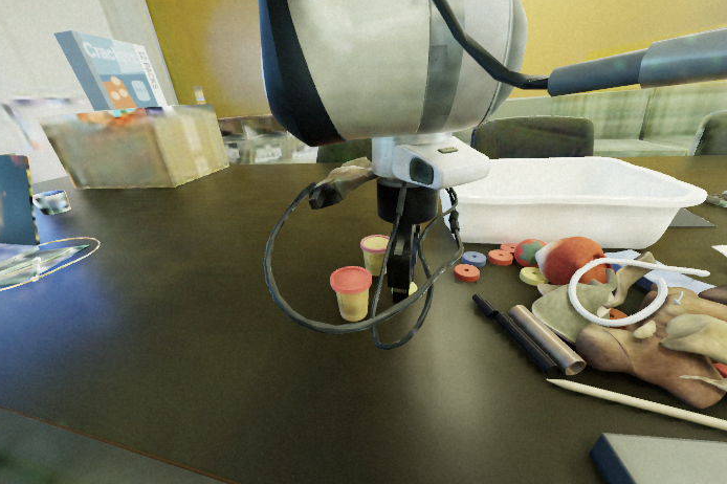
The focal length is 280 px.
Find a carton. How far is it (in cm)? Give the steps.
Position in the image: (137, 158)
Endpoints: (130, 108), (135, 187)
Apparent span = sqrt((135 - 130)**2 + (187 - 108)**2) = 79 px
Physical span ~ 30.9 cm
Distance = focal length * physical span / apparent span = 280 * 30.9 / 79 = 109.5 cm
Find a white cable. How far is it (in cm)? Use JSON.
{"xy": [652, 308], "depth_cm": 28.8}
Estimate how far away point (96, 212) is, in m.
0.898
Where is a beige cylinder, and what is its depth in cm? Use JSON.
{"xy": [569, 356], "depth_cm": 27.6}
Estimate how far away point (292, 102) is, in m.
0.183
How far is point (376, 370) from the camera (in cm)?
30.3
